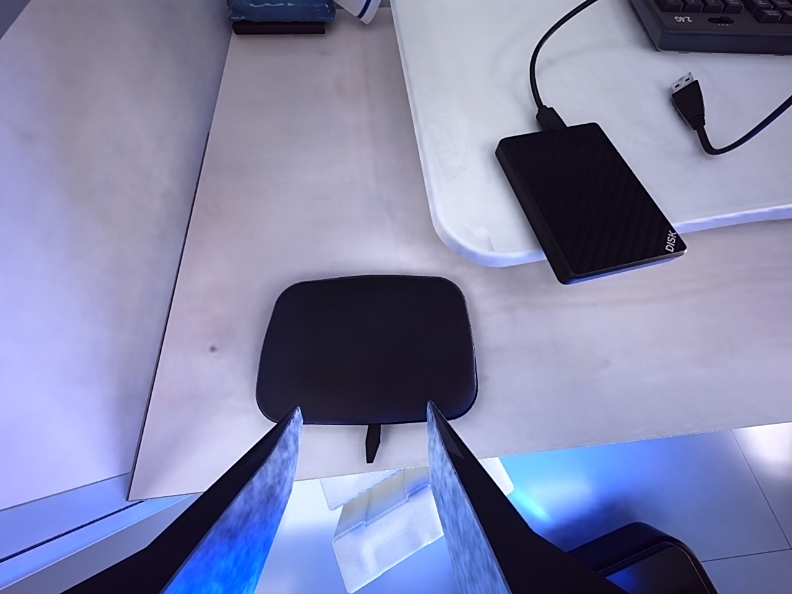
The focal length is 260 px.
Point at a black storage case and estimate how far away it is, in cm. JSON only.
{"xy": [408, 334], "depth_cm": 17.4}
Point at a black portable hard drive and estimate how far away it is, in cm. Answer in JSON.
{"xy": [580, 181], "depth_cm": 17.3}
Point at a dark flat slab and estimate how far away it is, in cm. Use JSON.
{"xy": [257, 26], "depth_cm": 34.6}
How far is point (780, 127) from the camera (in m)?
0.213
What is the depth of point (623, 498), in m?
0.786
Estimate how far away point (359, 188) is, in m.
0.262
